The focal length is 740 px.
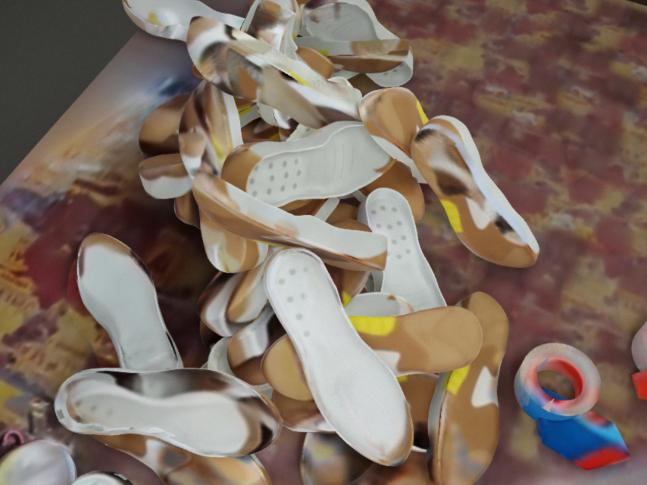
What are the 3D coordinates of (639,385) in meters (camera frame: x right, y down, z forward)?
(0.411, 0.187, 0.975)

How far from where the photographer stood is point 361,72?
1183mm

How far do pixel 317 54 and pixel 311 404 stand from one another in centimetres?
52.1

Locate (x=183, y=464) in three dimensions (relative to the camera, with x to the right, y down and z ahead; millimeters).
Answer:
(-167, 266, 874)

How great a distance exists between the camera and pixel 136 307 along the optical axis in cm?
100.7

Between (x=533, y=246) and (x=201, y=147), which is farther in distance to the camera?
(x=533, y=246)

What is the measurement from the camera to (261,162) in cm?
84.8

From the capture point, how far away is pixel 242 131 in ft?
3.74

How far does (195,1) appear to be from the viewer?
4.371 feet

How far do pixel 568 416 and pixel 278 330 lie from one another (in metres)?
0.38

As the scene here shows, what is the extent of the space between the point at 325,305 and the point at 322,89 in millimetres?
281

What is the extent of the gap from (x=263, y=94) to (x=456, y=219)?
318 mm

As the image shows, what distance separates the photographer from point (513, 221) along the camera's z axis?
0.99 m

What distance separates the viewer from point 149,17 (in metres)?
1.33

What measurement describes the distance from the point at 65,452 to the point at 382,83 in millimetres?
781

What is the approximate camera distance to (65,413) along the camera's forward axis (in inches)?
34.47

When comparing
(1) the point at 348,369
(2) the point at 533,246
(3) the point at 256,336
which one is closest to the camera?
(1) the point at 348,369

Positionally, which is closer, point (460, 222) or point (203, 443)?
point (203, 443)

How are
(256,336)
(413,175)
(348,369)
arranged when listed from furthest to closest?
1. (413,175)
2. (256,336)
3. (348,369)

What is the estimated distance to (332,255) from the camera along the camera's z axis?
863mm

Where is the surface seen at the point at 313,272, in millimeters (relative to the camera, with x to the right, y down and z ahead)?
(-12, 34, 833)

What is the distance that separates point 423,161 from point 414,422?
0.34m

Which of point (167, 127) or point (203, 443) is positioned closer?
point (203, 443)
